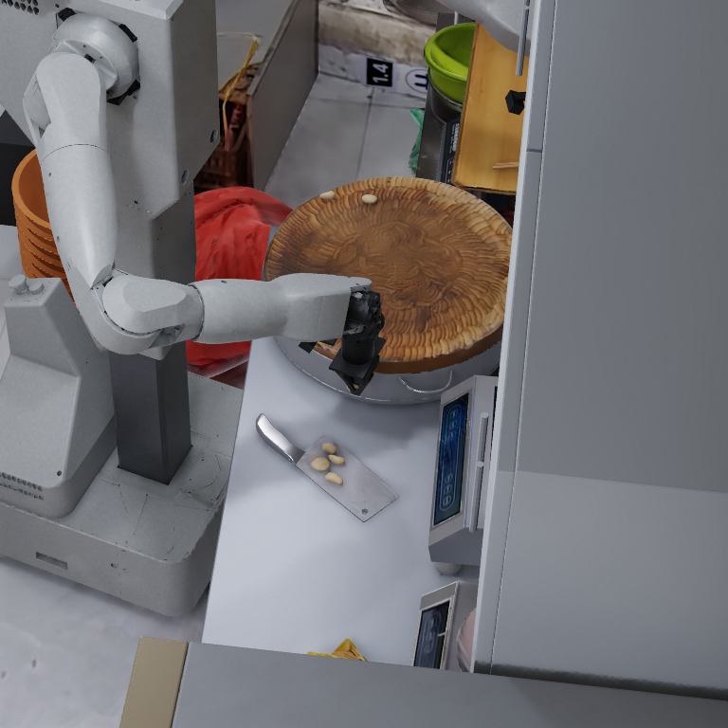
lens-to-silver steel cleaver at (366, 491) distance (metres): 3.79
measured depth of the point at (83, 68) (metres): 3.54
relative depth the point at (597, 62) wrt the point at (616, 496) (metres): 0.39
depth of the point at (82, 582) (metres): 4.56
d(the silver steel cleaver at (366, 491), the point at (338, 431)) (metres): 0.15
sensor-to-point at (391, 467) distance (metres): 3.84
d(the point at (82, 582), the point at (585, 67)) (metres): 2.49
